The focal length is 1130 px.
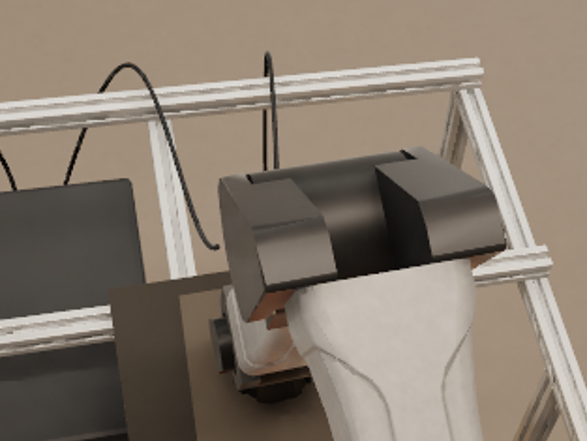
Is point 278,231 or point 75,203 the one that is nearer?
point 278,231

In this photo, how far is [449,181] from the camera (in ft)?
1.403

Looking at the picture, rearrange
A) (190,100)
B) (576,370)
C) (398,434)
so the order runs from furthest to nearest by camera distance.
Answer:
(190,100) > (576,370) > (398,434)

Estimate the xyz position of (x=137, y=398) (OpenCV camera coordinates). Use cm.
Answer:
(-10.8, 12.5, 80.6)

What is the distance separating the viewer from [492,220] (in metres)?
0.404

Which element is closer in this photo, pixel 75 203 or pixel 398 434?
pixel 398 434

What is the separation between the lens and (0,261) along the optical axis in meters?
0.975

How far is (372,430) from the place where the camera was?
39.0 centimetres

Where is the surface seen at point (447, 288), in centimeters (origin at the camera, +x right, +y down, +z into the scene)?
(5.5, 2.4, 40.1)

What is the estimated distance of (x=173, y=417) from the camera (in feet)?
2.619

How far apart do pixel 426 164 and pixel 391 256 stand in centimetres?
4.1

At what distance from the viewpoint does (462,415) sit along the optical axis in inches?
15.52

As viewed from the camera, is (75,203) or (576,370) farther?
(75,203)

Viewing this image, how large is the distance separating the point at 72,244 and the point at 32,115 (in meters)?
0.112

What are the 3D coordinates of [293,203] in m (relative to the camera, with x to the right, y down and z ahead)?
(0.000, -0.006, 0.423)

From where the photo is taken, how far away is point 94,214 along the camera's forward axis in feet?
3.299

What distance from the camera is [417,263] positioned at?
0.422 metres

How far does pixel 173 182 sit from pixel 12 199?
153 mm

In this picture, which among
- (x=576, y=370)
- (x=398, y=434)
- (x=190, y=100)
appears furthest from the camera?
(x=190, y=100)

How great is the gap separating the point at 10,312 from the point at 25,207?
0.346ft

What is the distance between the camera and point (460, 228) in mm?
402

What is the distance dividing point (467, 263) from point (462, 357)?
35 mm

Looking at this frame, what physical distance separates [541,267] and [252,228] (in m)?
0.541
